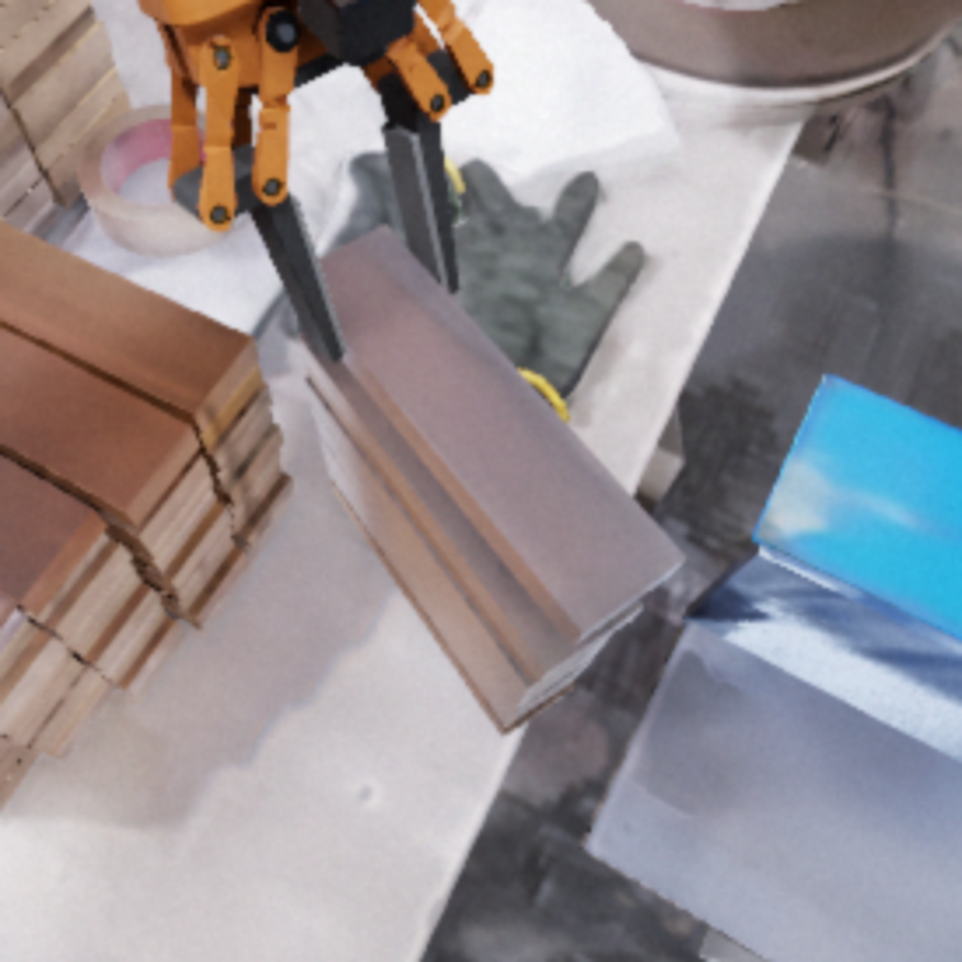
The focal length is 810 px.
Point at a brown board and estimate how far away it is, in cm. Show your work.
Location: (512, 463)
Edges: (343, 247), (631, 605)
Span in the image = sqrt((631 - 343)^2 + (605 - 247)^2) = 459 px
Physical span ≈ 17.5 cm
Depth = focal length * physical span / span in the image = 810 * 17.5 / 459 = 30.9 cm
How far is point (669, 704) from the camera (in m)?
0.414
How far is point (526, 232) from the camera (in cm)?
55.6
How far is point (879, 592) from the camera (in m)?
0.338
